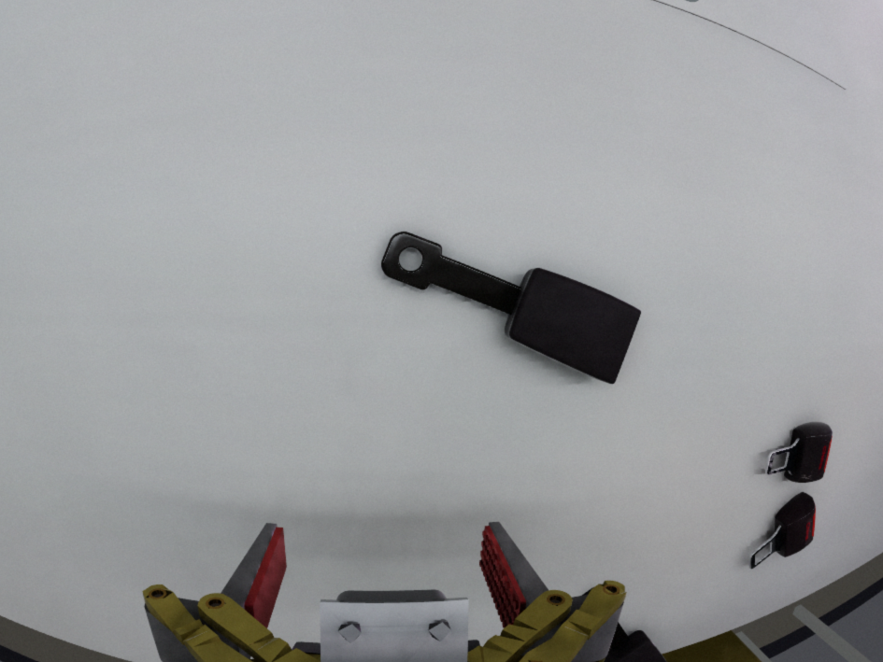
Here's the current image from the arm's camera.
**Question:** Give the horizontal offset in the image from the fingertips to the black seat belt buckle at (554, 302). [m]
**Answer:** right: 0.099 m

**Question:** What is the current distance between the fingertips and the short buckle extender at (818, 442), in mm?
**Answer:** around 387 mm

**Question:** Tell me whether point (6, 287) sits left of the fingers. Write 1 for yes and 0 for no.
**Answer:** 1

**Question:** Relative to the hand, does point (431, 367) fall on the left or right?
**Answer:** right

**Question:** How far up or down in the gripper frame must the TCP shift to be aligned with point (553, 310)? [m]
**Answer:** up: 0.100 m

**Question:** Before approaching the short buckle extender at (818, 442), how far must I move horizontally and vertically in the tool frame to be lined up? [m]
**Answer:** right: 0.382 m, down: 0.010 m

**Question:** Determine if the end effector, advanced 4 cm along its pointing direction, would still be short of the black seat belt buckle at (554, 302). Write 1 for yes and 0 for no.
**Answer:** 1

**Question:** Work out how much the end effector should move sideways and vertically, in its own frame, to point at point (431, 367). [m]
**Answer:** right: 0.031 m, up: 0.063 m

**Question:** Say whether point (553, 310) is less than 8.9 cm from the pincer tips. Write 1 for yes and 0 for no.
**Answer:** 0

